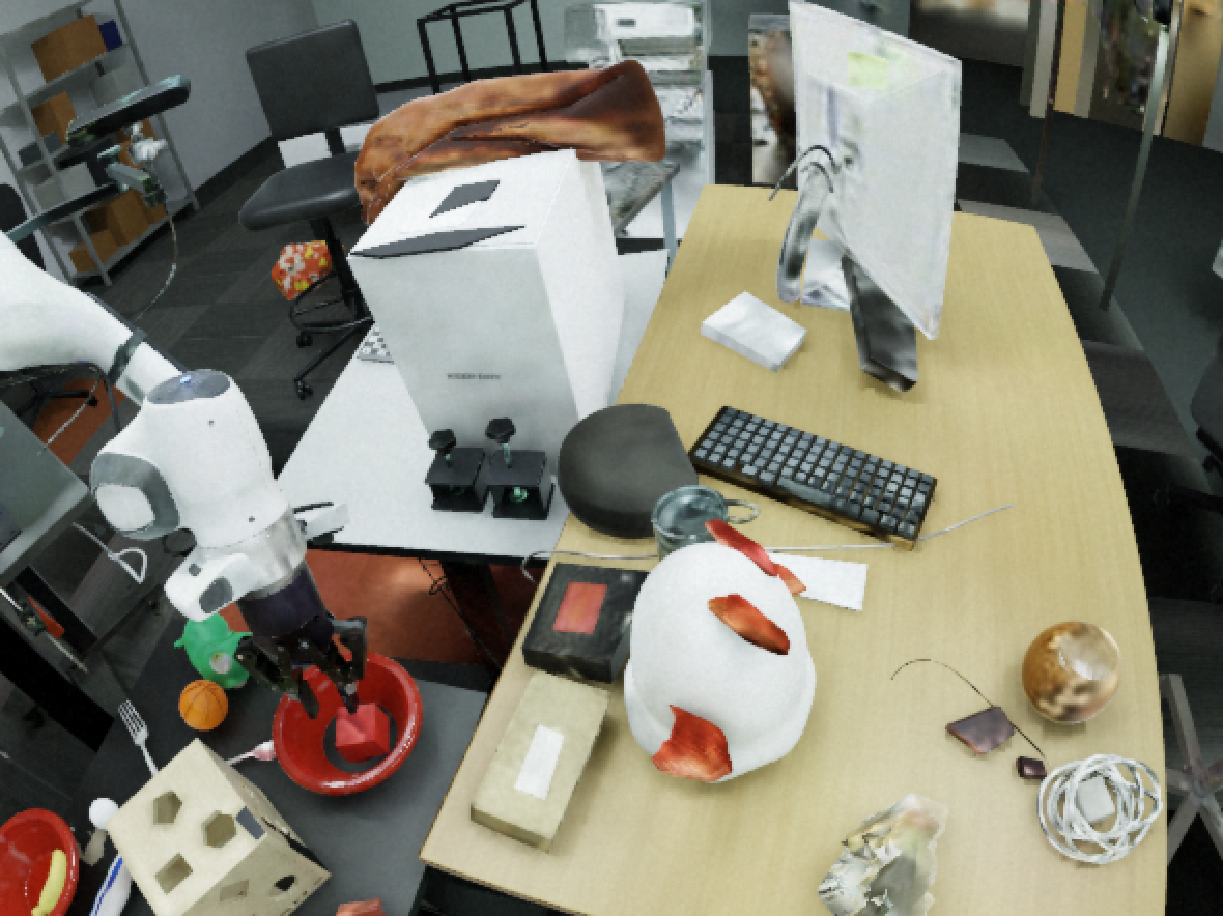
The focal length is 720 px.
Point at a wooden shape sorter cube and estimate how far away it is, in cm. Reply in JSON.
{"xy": [208, 881], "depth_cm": 53.5}
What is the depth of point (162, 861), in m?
0.552
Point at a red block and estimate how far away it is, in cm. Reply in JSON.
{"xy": [374, 730], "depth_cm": 72.5}
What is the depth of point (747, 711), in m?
0.578
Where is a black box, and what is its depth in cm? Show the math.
Pixel: (581, 637)
Endpoints: (567, 675), (597, 566)
Size in the image = √((597 - 567)² + (675 - 566)²) = 113 px
Actual size ≈ 12.4 cm
Distance = focal length · actual size / size in the image = 720 · 12.4 / 113 = 79.0 cm
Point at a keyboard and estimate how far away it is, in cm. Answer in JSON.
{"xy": [728, 440], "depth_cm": 92.7}
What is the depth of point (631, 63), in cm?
98.3
